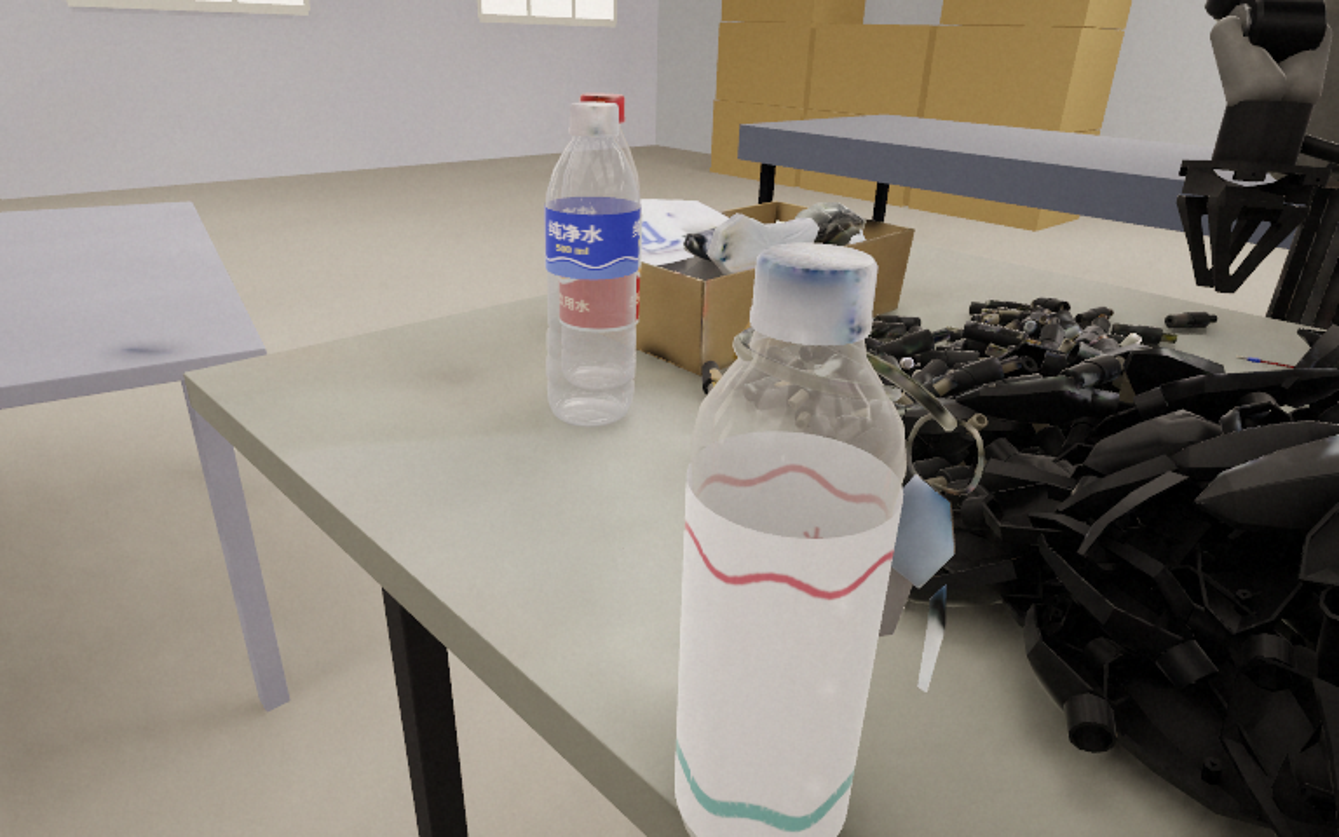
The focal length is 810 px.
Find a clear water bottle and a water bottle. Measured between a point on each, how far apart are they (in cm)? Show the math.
Clear water bottle: at (577, 337), depth ≈ 56.7 cm
Water bottle: at (825, 440), depth ≈ 20.8 cm
Offset across the image ≈ 12.1 cm
Depth offset = 56.7 − 20.8 = 35.9 cm
Distance = √(offset across the image² + depth offset²) = √(12.1² + 35.9²) = 37.9 cm
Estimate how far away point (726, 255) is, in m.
0.707
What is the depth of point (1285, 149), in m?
0.619
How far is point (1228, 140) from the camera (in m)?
0.638
